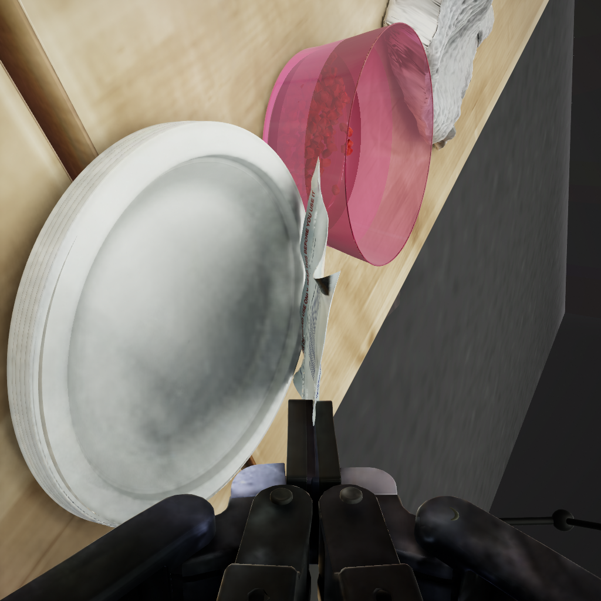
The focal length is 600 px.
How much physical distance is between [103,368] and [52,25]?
0.108 meters

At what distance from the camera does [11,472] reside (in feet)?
0.631

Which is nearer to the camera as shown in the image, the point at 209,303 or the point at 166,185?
the point at 166,185

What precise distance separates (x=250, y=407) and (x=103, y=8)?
171 mm

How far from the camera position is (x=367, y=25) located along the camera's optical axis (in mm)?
359

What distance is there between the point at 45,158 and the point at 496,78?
1.947ft

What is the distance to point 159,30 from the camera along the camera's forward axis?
0.215m

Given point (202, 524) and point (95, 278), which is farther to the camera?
point (95, 278)

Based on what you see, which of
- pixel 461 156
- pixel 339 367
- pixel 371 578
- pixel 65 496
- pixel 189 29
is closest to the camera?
pixel 371 578

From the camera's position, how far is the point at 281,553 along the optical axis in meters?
0.106

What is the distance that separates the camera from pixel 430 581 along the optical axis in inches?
4.43

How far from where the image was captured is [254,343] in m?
0.280

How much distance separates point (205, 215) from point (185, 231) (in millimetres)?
12

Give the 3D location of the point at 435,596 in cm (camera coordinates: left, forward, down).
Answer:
(-2.6, 11.3, 5.6)

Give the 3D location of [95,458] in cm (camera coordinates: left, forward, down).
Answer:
(6.8, 19.9, 5.3)

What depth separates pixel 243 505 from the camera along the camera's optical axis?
12.5 cm

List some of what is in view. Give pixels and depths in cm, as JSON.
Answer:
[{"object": "white packet", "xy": [314, 263], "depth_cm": 18.9}, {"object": "white plate", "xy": [111, 378], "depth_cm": 20.7}]

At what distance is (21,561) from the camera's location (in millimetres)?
202
